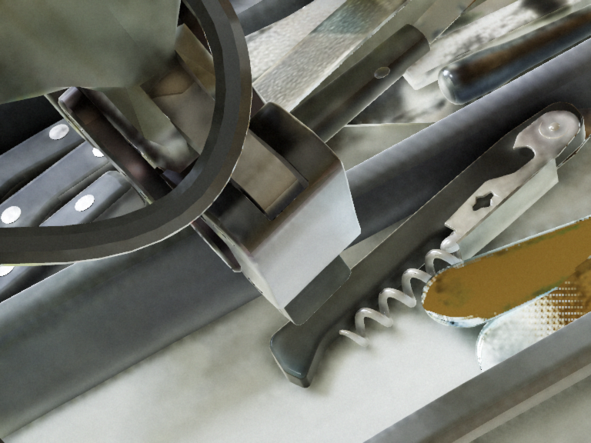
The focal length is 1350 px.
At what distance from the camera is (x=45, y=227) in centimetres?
19.3

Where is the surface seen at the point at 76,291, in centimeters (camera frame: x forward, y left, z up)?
(40.9, 6.6, -2.1)

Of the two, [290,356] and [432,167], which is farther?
[432,167]

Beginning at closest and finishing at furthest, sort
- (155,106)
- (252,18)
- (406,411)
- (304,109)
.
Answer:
(155,106), (406,411), (304,109), (252,18)

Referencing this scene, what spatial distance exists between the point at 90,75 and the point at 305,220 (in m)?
0.05

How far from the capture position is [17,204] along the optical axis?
1.541 ft

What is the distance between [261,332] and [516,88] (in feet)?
0.38

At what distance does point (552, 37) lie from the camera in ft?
1.51

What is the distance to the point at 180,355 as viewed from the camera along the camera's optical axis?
42.8cm

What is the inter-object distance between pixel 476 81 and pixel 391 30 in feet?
0.20

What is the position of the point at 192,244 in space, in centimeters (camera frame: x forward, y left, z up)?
(41.4, 3.2, -0.7)

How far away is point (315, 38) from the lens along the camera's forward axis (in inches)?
18.86

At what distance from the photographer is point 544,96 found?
443 millimetres

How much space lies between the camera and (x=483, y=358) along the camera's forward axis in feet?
1.29

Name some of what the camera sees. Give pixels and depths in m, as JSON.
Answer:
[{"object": "black corkscrew", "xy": [302, 349], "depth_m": 0.407}, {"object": "paring knife", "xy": [365, 71], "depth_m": 0.467}]

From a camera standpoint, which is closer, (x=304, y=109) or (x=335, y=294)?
(x=335, y=294)

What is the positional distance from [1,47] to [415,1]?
28.7cm

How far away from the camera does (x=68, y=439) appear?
16.45 inches
